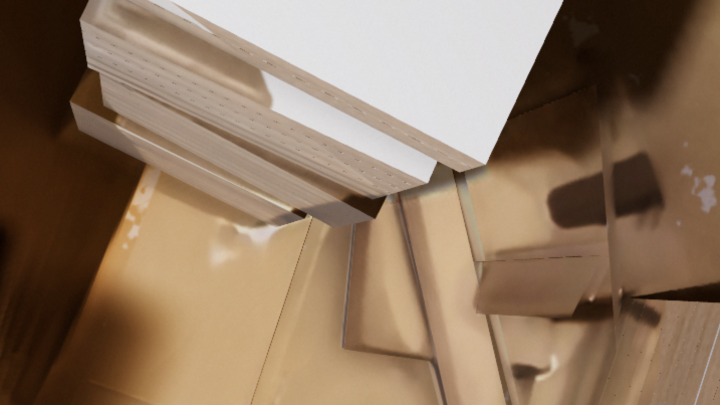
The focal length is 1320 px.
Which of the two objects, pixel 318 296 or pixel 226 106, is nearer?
pixel 226 106

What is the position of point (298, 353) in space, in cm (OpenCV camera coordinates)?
(-3.6, 8.8, 77.2)

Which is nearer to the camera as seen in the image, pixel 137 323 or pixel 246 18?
pixel 246 18

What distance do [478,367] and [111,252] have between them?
8.51 inches

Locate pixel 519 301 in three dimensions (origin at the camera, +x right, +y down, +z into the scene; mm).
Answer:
(91, 56, 750)

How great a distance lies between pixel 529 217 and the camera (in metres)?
0.78

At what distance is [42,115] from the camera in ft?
2.36

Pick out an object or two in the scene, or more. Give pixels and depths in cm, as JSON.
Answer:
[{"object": "stacked slab", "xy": [147, 36], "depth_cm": 41.1}, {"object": "wooden block", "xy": [211, 148], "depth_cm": 55.9}]

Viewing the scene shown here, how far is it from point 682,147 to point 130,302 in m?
0.35

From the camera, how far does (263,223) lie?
29.04 inches

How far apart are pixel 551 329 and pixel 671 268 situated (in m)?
0.09

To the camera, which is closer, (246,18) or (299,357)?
(246,18)

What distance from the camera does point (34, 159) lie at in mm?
718

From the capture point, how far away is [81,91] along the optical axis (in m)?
0.60

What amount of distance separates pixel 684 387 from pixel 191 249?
0.899 feet

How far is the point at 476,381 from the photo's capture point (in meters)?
0.75

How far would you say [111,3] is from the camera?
0.41 metres

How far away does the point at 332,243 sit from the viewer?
77.9 cm
